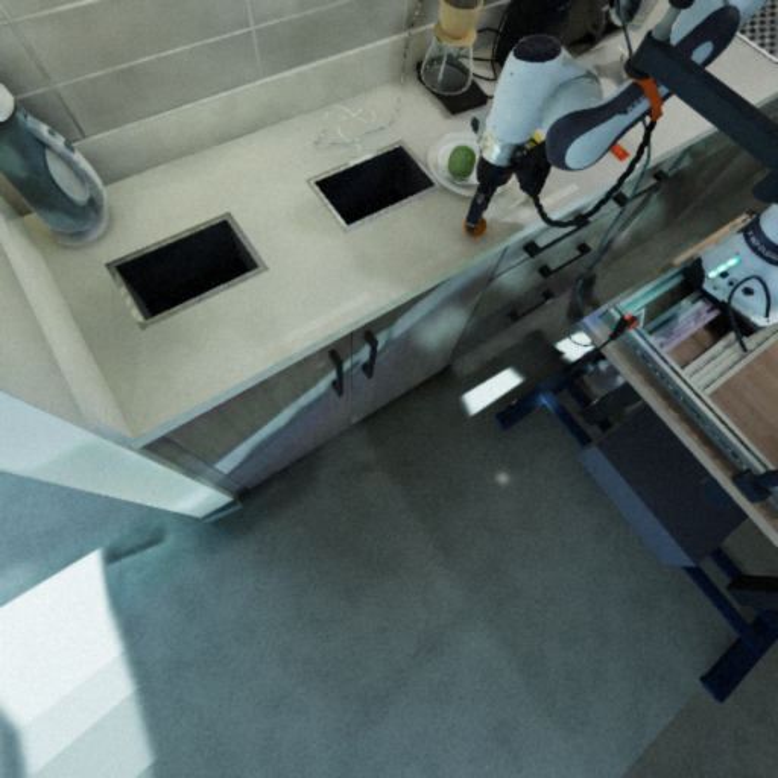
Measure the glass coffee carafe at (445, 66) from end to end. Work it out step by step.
Actual size ~ 13.0 cm
Endpoints: (423, 62), (472, 72)
Apparent size = sqrt((472 - 423)**2 + (72 - 62)**2) = 50 px
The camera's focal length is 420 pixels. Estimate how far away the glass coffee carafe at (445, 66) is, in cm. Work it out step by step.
Distance from the camera = focal length * actual size / apparent size = 420 * 13.0 / 50 = 109.2 cm
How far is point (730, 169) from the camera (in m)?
1.910
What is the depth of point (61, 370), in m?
0.679
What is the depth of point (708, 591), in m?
1.482
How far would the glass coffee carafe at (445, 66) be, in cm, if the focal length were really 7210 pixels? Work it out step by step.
Distance from the camera = focal length * actual size / apparent size = 7210 * 13.0 / 50 = 1874.6 cm
